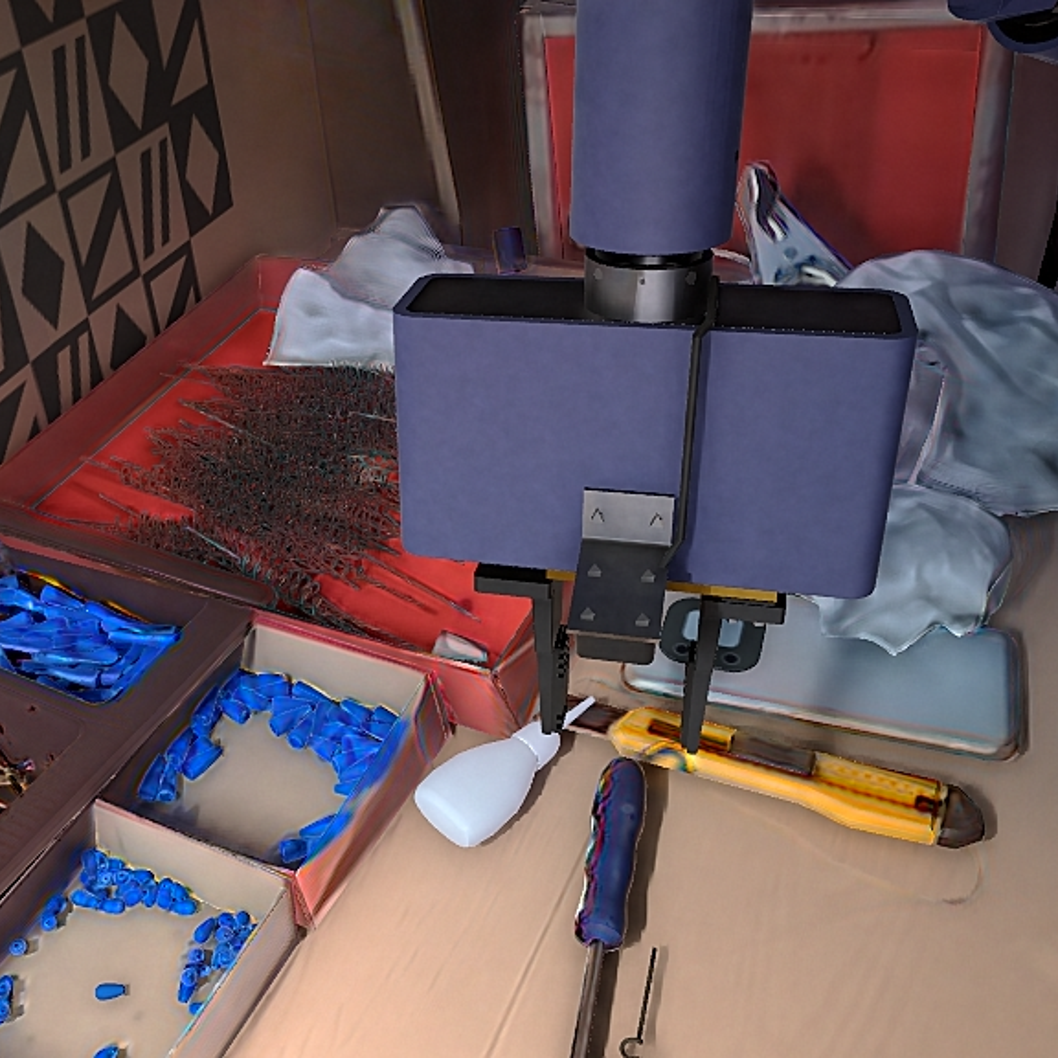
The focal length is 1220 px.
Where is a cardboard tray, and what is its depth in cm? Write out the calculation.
Location: (223, 766)
Edges: (217, 848), (357, 647)
Span in the image = sqrt((357 - 217)^2 + (848 - 647)^2) = 245 px
Actual span ≈ 10.6 cm
Distance from the camera = focal length * actual span / span in the image = 1220 * 10.6 / 245 = 52.8 cm
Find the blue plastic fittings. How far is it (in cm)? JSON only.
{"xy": [37, 641], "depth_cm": 60.0}
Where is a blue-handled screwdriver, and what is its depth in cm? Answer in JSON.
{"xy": [607, 893], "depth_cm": 45.7}
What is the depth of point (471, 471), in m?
0.384
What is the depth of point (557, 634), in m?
0.431
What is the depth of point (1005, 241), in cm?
97.5
